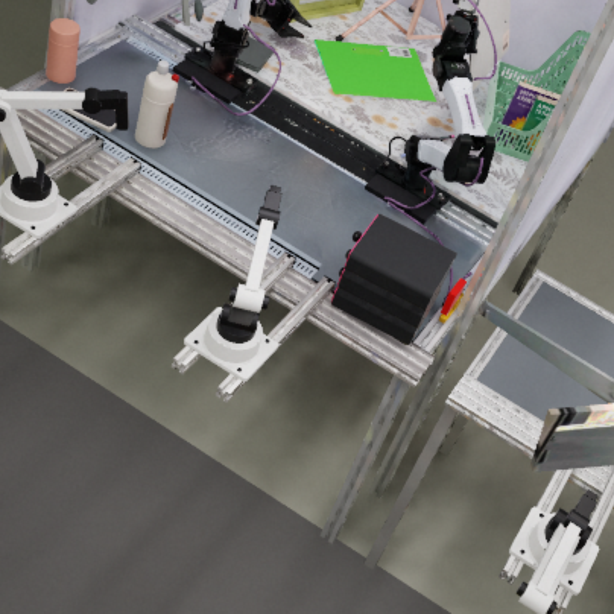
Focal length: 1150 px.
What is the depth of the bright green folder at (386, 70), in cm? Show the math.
Real size: about 31.4 cm
Edge pixels: (323, 66), (425, 74)
Size in pixels = sqrt((425 - 323)^2 + (74 - 66)^2) = 102 px
Distance from the camera = focal length * real size / size in pixels = 1150 * 31.4 / 102 = 354.0 cm
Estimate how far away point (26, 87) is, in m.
2.839
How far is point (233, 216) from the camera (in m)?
2.799
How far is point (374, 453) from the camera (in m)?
2.807
